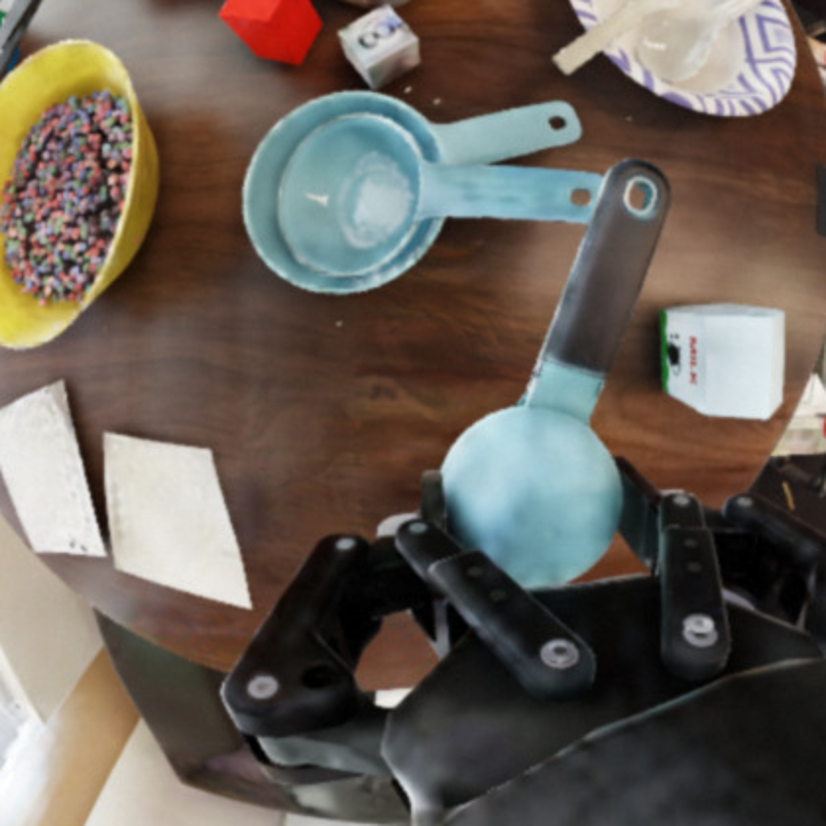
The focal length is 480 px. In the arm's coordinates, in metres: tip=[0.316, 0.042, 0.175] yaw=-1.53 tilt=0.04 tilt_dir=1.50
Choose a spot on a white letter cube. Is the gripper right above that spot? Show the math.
White letter cube: pixel (378, 59)
Where the gripper would land: (496, 407)
Error right in the image ≈ -0.051 m
Error up in the image ≈ 0.187 m
Image right, in the arm's axes = (cos(yaw), sin(yaw)) = (cos(-1.53), sin(-1.53)) = (0.041, -0.999)
Image up, in the arm's axes = (-sin(yaw), cos(yaw)) = (0.999, 0.041)
Move = error right × image right + error up × image up = -0.051 × (0.041, -0.999) + 0.187 × (0.999, 0.041) = (0.185, 0.059) m
Goal = tip + move = (0.316, 0.042) + (0.185, 0.059) = (0.501, 0.101) m
Distance to move = √(0.185² + 0.059²) = 0.194 m
Lined up (within 0.02 m)? 0.194 ≥ 0.02, so no
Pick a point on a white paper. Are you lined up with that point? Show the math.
White paper: pixel (46, 474)
Where the gripper would land: (496, 407)
Error right in the image ≈ -0.346 m
Error up in the image ≈ -0.030 m
Image right, in the arm's axes = (cos(yaw), sin(yaw)) = (cos(-1.53), sin(-1.53)) = (0.041, -0.999)
Image up, in the arm's axes = (-sin(yaw), cos(yaw)) = (0.999, 0.041)
Move = error right × image right + error up × image up = -0.346 × (0.041, -0.999) + (-0.030) × (0.999, 0.041) = (-0.044, 0.344) m
Goal = tip + move = (0.316, 0.042) + (-0.044, 0.344) = (0.272, 0.386) m
Distance to move = √((-0.044)² + 0.344²) = 0.347 m
Lined up (within 0.02 m)? 0.347 ≥ 0.02, so no
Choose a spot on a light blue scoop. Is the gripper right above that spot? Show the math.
Light blue scoop: pixel (510, 128)
Where the gripper would land: (496, 407)
Error right in the image ≈ 0.008 m
Error up in the image ≈ 0.141 m
Image right, in the arm's axes = (cos(yaw), sin(yaw)) = (cos(-1.53), sin(-1.53)) = (0.041, -0.999)
Image up, in the arm's axes = (-sin(yaw), cos(yaw)) = (0.999, 0.041)
Move = error right × image right + error up × image up = 0.008 × (0.041, -0.999) + 0.141 × (0.999, 0.041) = (0.141, -0.002) m
Goal = tip + move = (0.316, 0.042) + (0.141, -0.002) = (0.457, 0.040) m
Distance to move = √(0.141² + (-0.002)²) = 0.141 m
Lined up (within 0.02 m)? 0.141 ≥ 0.02, so no
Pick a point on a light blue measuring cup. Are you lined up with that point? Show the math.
Light blue measuring cup: pixel (366, 221)
Where the gripper would land: (496, 407)
Error right in the image ≈ -0.063 m
Error up in the image ≈ 0.106 m
Image right, in the arm's axes = (cos(yaw), sin(yaw)) = (cos(-1.53), sin(-1.53)) = (0.041, -0.999)
Image up, in the arm's axes = (-sin(yaw), cos(yaw)) = (0.999, 0.041)
Move = error right × image right + error up × image up = -0.063 × (0.041, -0.999) + 0.106 × (0.999, 0.041) = (0.103, 0.067) m
Goal = tip + move = (0.316, 0.042) + (0.103, 0.067) = (0.419, 0.109) m
Distance to move = √(0.103² + 0.067²) = 0.123 m
Lined up (within 0.02 m)? 0.123 ≥ 0.02, so no
